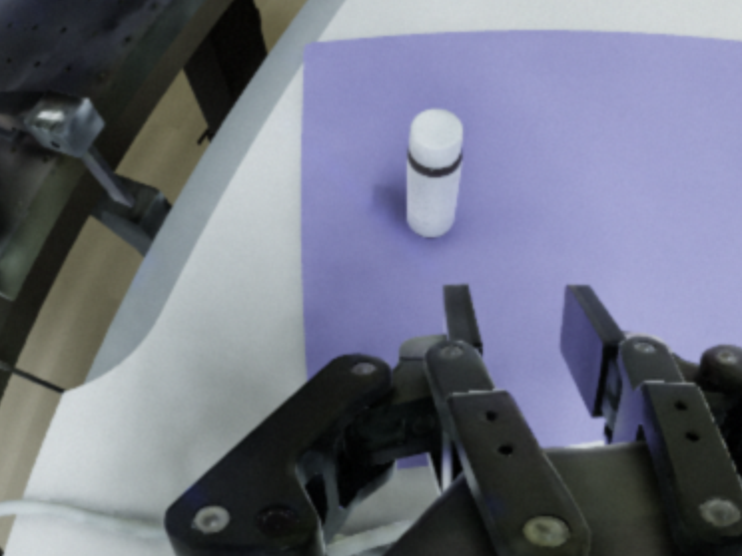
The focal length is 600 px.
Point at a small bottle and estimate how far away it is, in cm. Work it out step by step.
Pixel: (427, 164)
Endpoints: (407, 174), (460, 174)
Span in the image = 460 - 407 = 53 px
Real span: about 2.3 cm
Distance = focal length * real span / span in the image = 600 * 2.3 / 53 = 26.0 cm
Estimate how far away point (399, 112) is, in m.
0.326
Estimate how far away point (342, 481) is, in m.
0.120
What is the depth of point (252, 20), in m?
0.556
